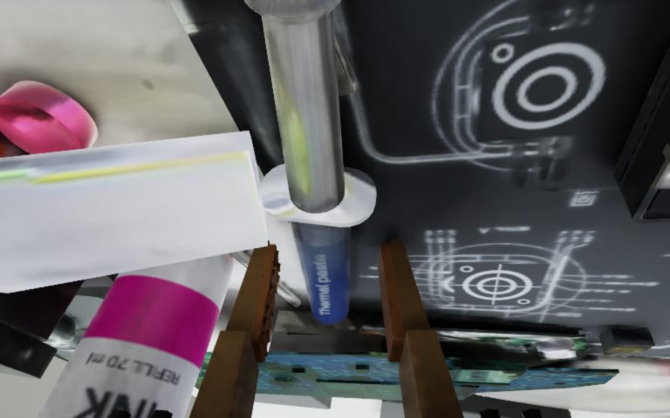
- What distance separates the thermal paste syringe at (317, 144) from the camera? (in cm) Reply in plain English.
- Estimated at 7.2 cm.
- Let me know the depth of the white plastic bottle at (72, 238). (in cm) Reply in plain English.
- 7.1 cm, roughly.
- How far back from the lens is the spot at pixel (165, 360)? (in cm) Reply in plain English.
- About 11.4 cm from the camera.
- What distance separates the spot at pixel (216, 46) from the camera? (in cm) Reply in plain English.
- Estimated at 7.8 cm.
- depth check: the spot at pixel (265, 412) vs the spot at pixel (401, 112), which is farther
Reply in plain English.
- The spot at pixel (265, 412) is deeper.
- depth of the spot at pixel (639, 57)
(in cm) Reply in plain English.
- 6.7 cm from the camera.
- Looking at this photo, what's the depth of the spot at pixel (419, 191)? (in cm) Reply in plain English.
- Around 10.4 cm.
